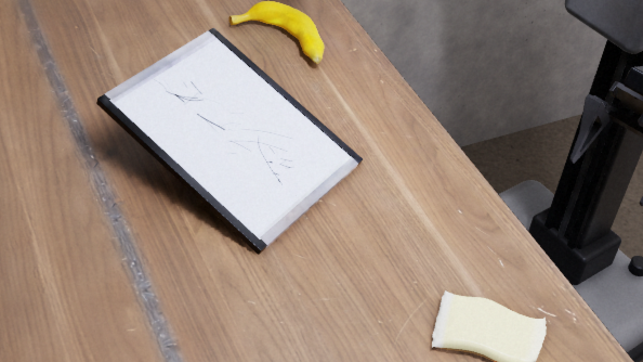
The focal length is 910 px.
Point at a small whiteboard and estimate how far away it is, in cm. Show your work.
Pixel: (275, 141)
Edge pixels: (156, 62), (311, 207)
Span in the image = √((311 - 156)² + (207 - 62)²) = 212 px
Actual span ≈ 27.8 cm
Distance from the camera = focal length × actual span / span in the image = 910 × 27.8 / 212 = 119.3 cm
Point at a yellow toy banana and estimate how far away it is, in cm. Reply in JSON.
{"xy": [277, 12], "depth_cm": 142.0}
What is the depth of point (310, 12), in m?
1.481
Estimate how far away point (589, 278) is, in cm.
200.2
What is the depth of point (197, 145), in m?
1.128
